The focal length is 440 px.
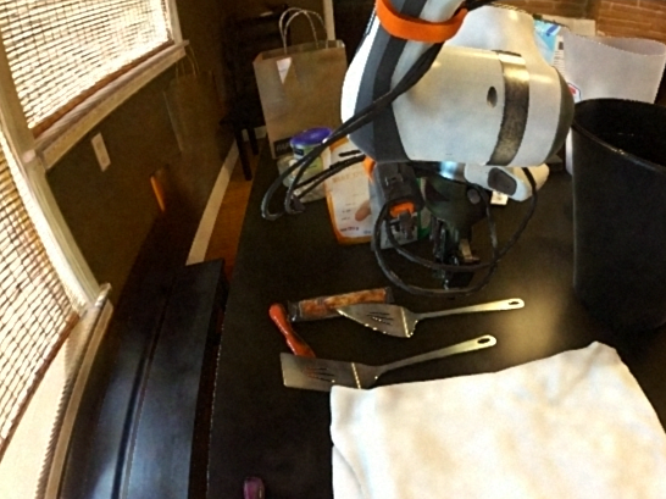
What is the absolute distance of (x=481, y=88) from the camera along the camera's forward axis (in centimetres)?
28.4

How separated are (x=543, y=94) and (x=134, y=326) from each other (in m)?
1.216

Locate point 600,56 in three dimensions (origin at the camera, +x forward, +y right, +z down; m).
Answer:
(0.675, 0.476, -0.388)

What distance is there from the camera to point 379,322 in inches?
23.04

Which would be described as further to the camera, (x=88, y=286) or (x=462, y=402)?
(x=88, y=286)

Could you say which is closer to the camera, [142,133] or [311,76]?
[311,76]

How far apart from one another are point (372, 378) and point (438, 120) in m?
0.343

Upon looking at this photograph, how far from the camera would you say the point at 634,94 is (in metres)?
0.691

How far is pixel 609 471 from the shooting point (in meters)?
0.340

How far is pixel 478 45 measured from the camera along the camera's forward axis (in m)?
0.339

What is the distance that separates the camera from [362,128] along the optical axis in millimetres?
307

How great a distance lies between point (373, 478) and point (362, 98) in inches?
13.57

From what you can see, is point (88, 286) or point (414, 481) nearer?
point (414, 481)

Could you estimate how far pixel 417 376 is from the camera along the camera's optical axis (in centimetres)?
52.1

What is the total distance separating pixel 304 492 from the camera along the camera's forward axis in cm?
42.2

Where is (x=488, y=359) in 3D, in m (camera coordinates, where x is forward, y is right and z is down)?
(0.521, 0.195, 0.139)

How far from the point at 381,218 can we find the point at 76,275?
103.7cm
